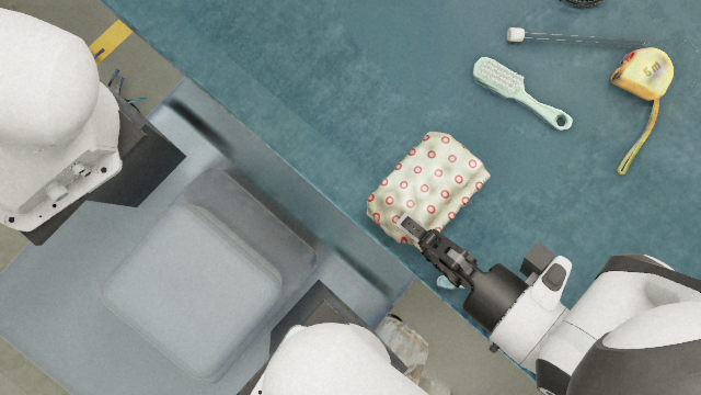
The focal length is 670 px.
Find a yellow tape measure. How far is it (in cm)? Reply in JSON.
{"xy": [655, 69], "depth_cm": 96.5}
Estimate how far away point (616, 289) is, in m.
0.676
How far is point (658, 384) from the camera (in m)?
0.281
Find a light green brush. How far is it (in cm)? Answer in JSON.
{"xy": [492, 79], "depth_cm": 95.3}
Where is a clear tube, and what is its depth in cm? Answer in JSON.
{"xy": [562, 38], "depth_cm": 97.3}
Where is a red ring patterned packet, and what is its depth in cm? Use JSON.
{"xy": [421, 183], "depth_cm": 86.0}
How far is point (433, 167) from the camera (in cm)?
86.3
